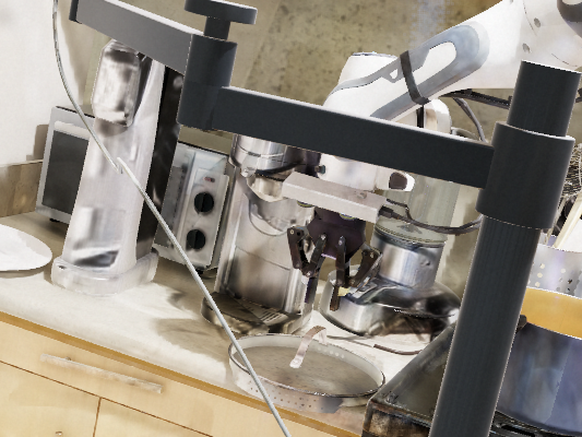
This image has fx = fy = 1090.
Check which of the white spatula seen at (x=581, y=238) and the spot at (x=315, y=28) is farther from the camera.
spot at (x=315, y=28)

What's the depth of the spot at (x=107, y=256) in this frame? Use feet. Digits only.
5.6

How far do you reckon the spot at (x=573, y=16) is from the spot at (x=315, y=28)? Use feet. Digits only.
3.4

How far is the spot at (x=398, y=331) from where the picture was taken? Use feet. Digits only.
5.8

